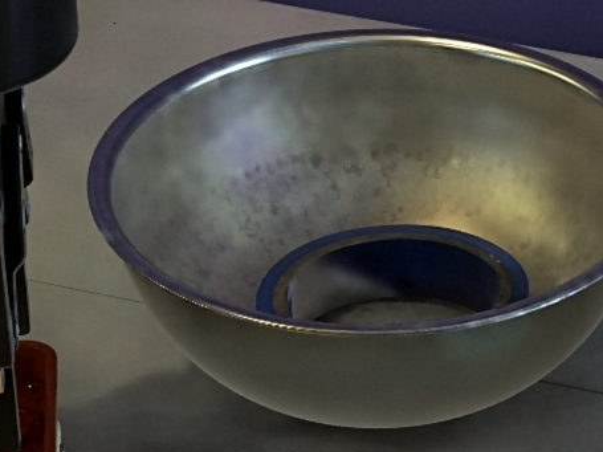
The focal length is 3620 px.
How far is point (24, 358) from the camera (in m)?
1.214
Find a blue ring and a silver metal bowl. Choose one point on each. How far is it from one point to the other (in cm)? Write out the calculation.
Blue ring: pixel (472, 272), depth ≈ 128.0 cm
Silver metal bowl: pixel (479, 162), depth ≈ 131.6 cm
Offset across the image ≈ 4.1 cm
Depth offset = 131.6 − 128.0 = 3.6 cm
Total distance = √(offset across the image² + depth offset²) = √(4.1² + 3.6²) = 5.5 cm
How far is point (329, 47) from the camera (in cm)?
130.8
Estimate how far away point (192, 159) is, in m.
1.296
